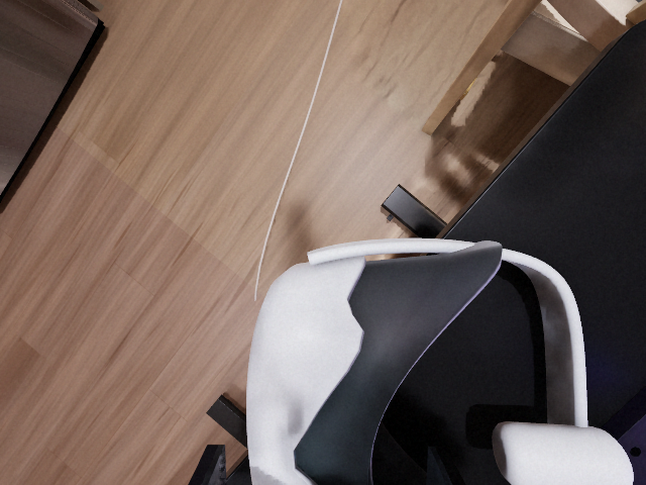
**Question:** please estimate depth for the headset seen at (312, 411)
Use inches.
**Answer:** Approx. 5.0 inches.

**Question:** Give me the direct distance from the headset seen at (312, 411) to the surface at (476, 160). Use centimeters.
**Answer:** Approx. 93.6 centimeters.

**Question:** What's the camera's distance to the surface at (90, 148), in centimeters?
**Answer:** Approx. 101.6 centimeters.

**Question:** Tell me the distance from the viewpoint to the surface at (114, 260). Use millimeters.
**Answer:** Approx. 1042 millimeters.

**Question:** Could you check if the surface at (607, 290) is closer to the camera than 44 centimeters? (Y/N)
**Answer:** Y.

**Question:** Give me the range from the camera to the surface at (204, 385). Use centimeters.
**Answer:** Approx. 104.2 centimeters.

